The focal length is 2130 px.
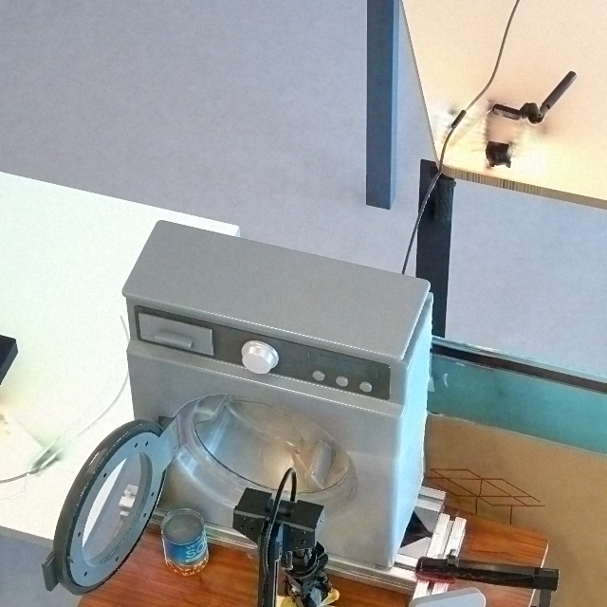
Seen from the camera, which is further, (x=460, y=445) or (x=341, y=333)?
(x=460, y=445)

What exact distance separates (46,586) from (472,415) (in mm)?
727

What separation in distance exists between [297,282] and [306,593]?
0.41 meters

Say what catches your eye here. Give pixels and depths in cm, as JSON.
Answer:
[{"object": "washing machine soap drawer", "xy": [174, 331], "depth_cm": 280.6}, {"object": "washing machine door", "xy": [91, 524], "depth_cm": 284.6}, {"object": "grey washing machine", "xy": [332, 361], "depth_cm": 275.4}, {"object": "tin can", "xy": [180, 557], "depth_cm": 304.0}, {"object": "washing machine dial", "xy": [261, 360], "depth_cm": 277.0}]

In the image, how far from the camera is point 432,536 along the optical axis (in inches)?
121.18

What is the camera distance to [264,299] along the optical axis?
277.9 cm

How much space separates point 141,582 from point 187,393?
0.35 meters

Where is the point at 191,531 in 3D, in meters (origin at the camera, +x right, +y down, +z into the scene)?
(-0.160, 0.326, 3.043)

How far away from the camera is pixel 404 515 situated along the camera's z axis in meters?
3.02

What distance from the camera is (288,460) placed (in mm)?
3083

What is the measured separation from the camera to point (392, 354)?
8.902ft

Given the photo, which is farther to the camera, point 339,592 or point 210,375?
point 339,592

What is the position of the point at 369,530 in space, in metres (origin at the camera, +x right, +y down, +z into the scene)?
(0.092, 0.317, 2.978)

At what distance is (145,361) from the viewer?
285.7 centimetres

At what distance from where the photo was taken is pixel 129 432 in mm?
2837

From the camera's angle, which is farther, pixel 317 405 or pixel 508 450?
pixel 508 450

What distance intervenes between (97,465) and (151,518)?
25.0 centimetres

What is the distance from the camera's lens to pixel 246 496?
262.5 centimetres
